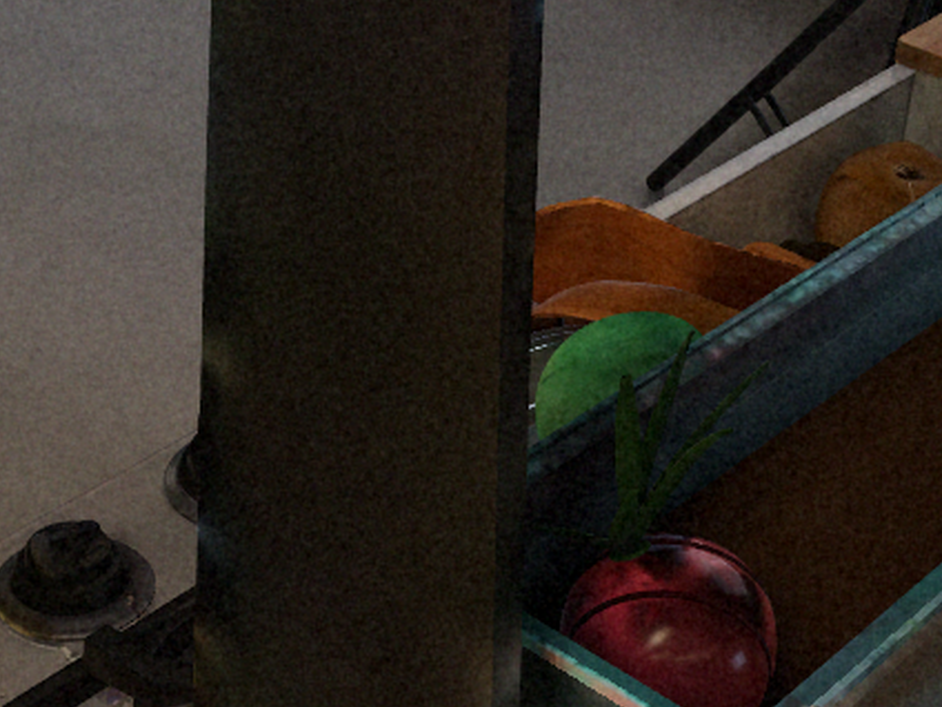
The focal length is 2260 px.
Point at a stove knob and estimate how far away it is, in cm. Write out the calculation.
Location: (92, 570)
Opposite edges: (13, 568), (128, 568)
Size in pixels = 128 - 13 = 115 px
Actual size ≈ 3.5 cm
Distance = focal length × actual size / size in pixels = 2260 × 3.5 / 115 = 68.8 cm
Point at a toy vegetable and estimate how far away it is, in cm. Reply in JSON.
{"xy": [703, 614], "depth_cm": 49.9}
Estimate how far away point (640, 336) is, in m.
0.705
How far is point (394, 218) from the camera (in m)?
0.401
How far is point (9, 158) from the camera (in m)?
2.099
